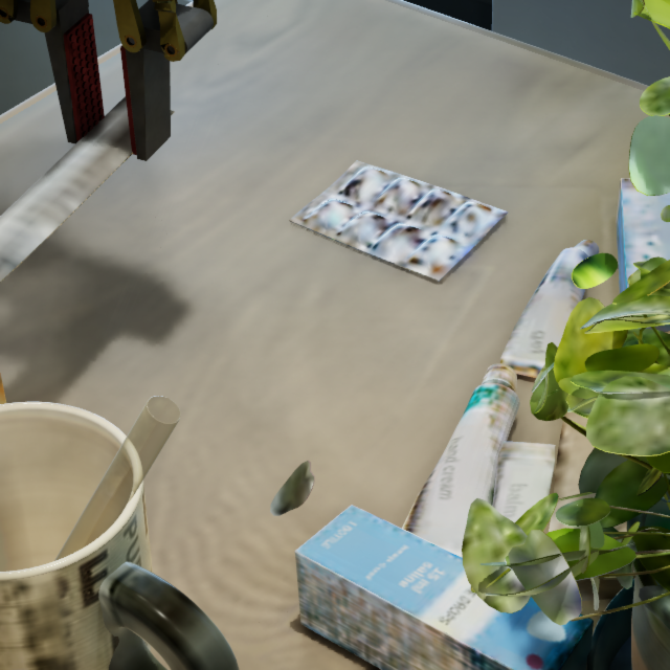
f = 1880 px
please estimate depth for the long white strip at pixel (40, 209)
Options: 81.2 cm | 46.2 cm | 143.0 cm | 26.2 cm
81.2 cm
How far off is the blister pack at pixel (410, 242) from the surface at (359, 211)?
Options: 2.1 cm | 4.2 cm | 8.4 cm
4.2 cm
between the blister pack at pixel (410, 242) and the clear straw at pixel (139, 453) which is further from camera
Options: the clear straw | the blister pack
the blister pack
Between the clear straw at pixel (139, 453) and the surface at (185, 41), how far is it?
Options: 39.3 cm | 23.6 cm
23.6 cm
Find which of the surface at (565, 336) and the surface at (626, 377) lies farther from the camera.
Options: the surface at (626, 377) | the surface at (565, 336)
the surface at (565, 336)
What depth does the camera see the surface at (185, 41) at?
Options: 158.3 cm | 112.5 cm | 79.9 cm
79.9 cm
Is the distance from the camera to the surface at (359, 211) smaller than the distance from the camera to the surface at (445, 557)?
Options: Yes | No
No
